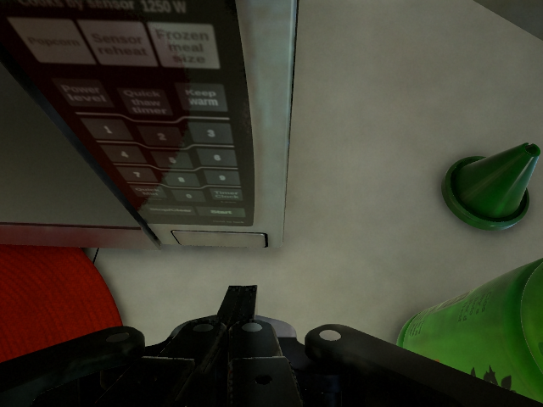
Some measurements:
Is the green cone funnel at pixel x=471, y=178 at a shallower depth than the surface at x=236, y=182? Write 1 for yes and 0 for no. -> 0
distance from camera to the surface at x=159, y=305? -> 270 millimetres.
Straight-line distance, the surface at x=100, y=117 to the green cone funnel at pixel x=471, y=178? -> 277 millimetres.
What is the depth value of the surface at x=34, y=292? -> 271 millimetres.
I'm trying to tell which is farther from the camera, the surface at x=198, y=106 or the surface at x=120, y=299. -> The surface at x=120, y=299.
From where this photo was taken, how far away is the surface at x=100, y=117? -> 135 millimetres.
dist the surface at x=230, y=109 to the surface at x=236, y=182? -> 53 millimetres.
